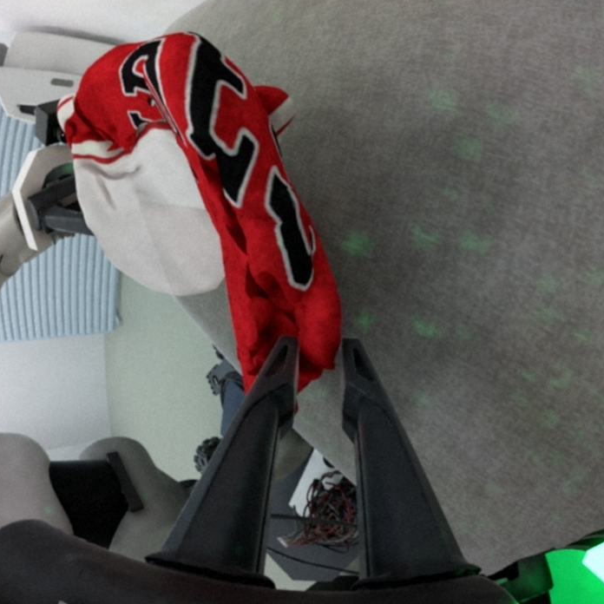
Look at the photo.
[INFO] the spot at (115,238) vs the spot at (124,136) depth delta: 0.056 m
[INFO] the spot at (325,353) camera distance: 0.093 m
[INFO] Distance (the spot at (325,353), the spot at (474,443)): 0.093 m
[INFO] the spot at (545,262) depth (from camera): 0.097 m
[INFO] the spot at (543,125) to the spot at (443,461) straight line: 0.158 m
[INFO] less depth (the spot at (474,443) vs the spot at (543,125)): The spot at (543,125)
